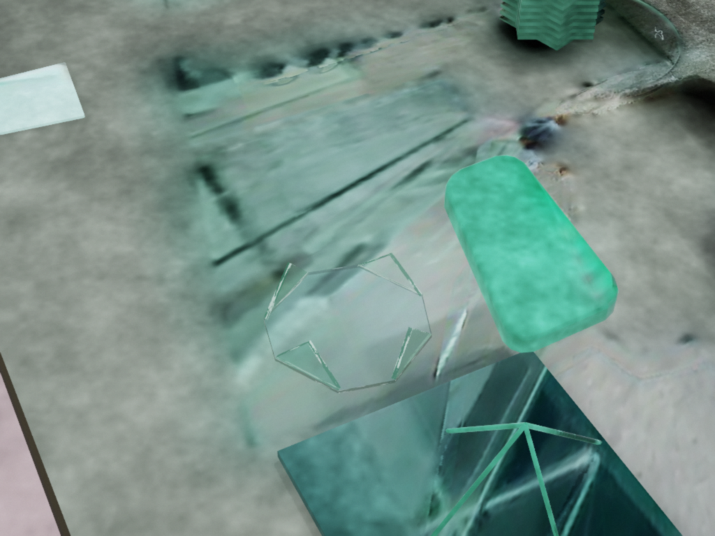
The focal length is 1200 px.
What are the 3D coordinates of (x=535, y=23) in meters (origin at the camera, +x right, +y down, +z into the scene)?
(0.212, -0.291, 1.429)

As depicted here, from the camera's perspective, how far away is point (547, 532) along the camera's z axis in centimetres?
95.8

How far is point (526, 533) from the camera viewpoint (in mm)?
957

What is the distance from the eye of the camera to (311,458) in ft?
3.29

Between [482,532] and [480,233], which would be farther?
[480,233]

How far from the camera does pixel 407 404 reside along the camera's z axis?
104.4 cm

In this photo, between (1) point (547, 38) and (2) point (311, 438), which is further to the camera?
(1) point (547, 38)

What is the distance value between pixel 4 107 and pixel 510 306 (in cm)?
66.0

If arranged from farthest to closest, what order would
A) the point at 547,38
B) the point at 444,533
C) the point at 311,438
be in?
1. the point at 547,38
2. the point at 311,438
3. the point at 444,533

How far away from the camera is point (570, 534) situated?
95.7 centimetres

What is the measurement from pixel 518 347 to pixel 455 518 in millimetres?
147

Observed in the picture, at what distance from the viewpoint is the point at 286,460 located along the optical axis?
39.39 inches

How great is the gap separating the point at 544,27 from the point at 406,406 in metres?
0.59

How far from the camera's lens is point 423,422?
3.383ft

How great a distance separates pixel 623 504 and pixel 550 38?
0.65 meters

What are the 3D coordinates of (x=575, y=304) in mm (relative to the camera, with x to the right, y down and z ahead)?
(177, 30, 975)

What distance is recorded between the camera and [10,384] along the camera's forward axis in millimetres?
1067

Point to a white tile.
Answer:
(46, 92)
